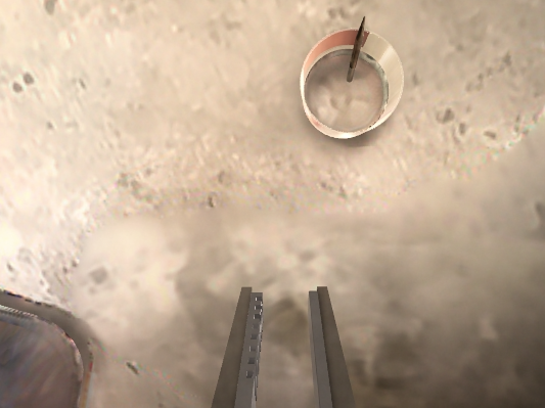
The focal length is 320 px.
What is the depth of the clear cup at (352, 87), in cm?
19.0
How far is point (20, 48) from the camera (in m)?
0.25
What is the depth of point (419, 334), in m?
0.26
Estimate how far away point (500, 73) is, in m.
0.23
